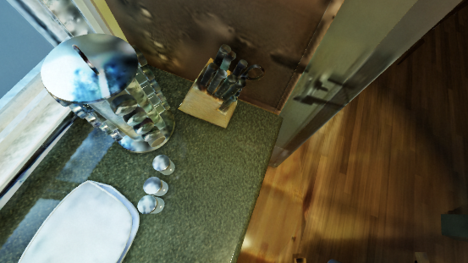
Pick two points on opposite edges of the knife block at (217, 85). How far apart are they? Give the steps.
Actual size: about 12.3 cm
Edge pixels: (199, 74), (237, 98)
Apparent size = sqrt((237 - 199)^2 + (98 - 74)^2) = 45 px
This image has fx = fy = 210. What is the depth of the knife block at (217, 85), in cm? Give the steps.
Depth = focal length * actual size / apparent size = 210 * 12.3 / 45 = 57.4 cm
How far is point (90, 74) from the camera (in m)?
0.40
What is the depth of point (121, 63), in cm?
42.4
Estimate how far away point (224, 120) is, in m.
0.68
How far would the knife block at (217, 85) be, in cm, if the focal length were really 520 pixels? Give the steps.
Depth = focal length * actual size / apparent size = 520 * 12.3 / 45 = 142.1 cm
